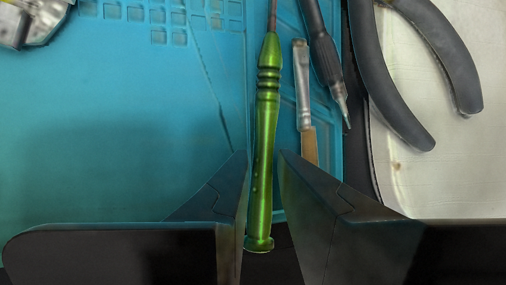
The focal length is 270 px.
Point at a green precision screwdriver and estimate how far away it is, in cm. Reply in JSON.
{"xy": [254, 232], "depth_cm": 10.7}
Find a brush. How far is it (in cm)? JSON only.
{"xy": [299, 64], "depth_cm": 11.7}
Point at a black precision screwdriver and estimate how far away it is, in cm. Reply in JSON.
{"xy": [312, 16], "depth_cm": 11.8}
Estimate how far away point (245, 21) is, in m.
0.114
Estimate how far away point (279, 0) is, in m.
0.122
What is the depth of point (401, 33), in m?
0.128
